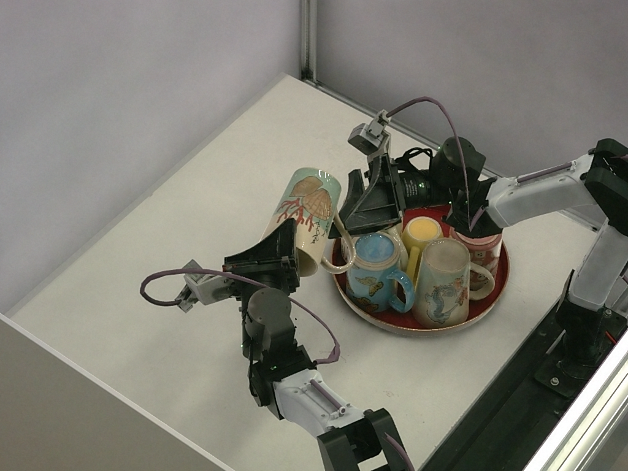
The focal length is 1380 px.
<question>The point at <61, 29> vs the point at <243, 148>: is the first one nearer the camera? Reply YES or NO.</question>
<answer>YES.</answer>
<question>Depth of the point at <616, 339> minus depth of the point at <299, 346> in m?</question>
<answer>Approximately 0.42 meters.</answer>
<question>Tell me the depth offset from the point at <305, 427> to the cream patterned mug @ <438, 288>. I need it in m.</question>
<answer>Approximately 0.45 meters.</answer>
<question>How far into the scene is the point at <84, 124>, counting from the camera in m?</question>
<answer>Approximately 2.23 meters.</answer>
